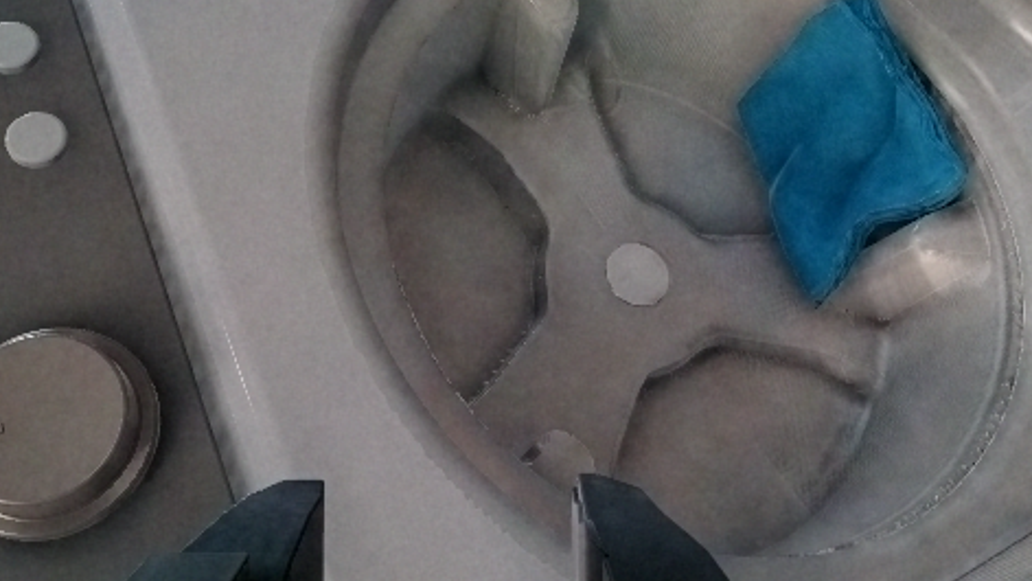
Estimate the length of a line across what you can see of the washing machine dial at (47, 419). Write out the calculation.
True size ≈ 4.7 cm
Endpoints: (47, 329), (47, 539)
Apparent size = 539 − 329 = 210 px
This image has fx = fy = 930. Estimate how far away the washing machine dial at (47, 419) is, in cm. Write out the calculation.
Distance = focal length × true size / apparent size = 930 × 4.7 / 210 = 20.8 cm
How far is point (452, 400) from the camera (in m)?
0.264
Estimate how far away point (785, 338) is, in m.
0.385
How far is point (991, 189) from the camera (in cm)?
34.4
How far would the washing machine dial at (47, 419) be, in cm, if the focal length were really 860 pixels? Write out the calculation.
Distance = focal length × true size / apparent size = 860 × 4.7 / 210 = 19.2 cm
